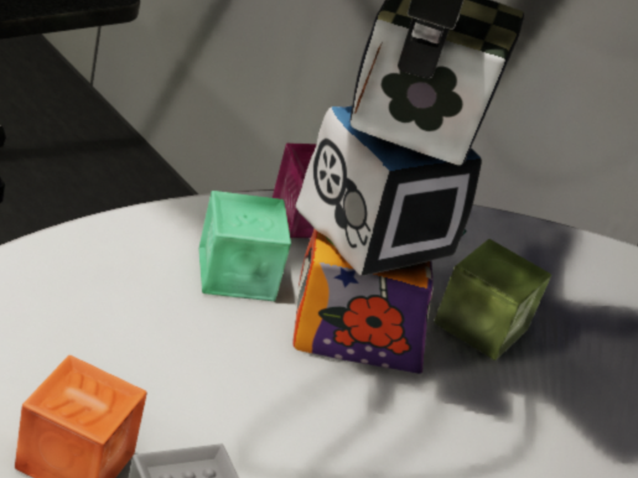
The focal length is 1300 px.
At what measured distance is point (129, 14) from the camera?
107.3 cm

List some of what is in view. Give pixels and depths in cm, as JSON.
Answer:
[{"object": "orange cube", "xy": [73, 405], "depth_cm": 73.0}, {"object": "mint green cube", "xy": [242, 253], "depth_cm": 90.7}]

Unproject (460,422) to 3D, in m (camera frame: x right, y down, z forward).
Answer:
(0.094, 0.123, 0.877)

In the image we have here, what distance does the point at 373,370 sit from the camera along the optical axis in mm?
899

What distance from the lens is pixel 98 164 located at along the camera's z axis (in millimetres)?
2363

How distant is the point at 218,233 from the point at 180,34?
143.7cm

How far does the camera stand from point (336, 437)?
2.745 ft

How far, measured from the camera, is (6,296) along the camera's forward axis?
87.1 cm

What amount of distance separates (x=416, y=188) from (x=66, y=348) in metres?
0.25

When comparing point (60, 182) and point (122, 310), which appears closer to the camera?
point (122, 310)

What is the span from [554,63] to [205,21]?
2.499 ft

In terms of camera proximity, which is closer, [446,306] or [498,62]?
[498,62]

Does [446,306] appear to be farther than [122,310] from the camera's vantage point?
Yes

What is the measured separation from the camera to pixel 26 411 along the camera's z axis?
2.365ft

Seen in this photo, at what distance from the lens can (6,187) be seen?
2.24 m

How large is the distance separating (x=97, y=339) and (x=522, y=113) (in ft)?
3.14

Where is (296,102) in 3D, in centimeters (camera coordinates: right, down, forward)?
(-3.6, -21.5, 205.5)

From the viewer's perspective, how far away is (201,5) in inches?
86.89
